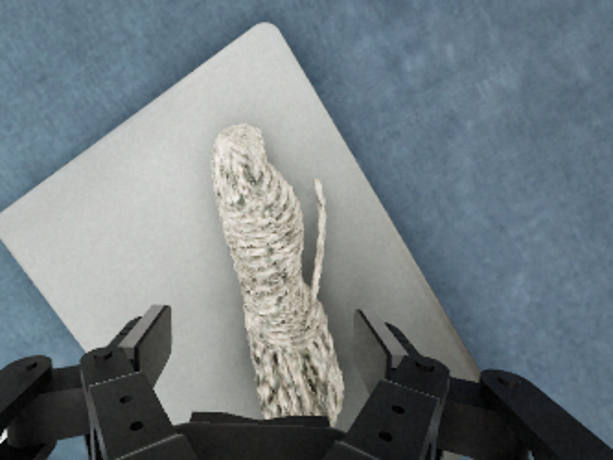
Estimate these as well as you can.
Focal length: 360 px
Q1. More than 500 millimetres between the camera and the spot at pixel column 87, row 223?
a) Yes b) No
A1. b) No

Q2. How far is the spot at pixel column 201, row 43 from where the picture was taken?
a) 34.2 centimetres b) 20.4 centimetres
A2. b) 20.4 centimetres

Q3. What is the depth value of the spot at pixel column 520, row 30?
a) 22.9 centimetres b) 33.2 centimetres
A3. a) 22.9 centimetres

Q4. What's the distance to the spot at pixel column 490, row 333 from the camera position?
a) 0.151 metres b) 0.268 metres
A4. b) 0.268 metres

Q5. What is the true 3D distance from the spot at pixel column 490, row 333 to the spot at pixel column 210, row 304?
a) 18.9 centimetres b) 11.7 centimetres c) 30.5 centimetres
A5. a) 18.9 centimetres

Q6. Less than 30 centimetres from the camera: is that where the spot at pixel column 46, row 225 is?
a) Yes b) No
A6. a) Yes

